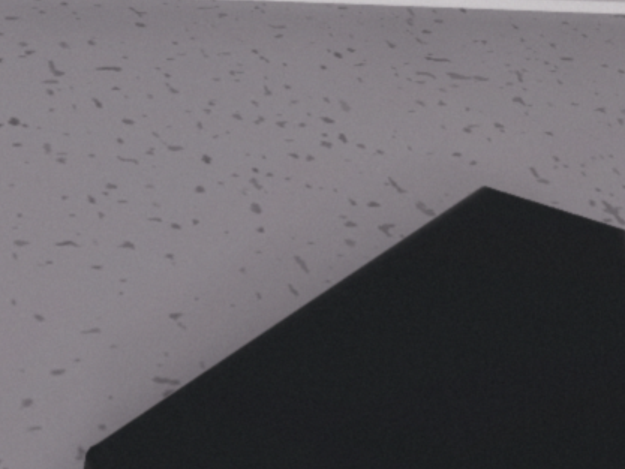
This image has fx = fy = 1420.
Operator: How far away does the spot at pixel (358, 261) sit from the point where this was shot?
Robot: About 294 mm.
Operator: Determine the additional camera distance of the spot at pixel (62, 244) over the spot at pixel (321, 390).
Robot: The spot at pixel (62, 244) is farther by 65 mm.
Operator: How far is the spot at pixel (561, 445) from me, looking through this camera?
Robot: Around 216 mm.
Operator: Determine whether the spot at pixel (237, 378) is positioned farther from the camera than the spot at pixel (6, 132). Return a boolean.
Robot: false
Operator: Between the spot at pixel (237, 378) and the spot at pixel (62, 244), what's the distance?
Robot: Around 79 mm.
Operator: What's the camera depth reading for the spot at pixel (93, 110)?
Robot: That's 318 mm.
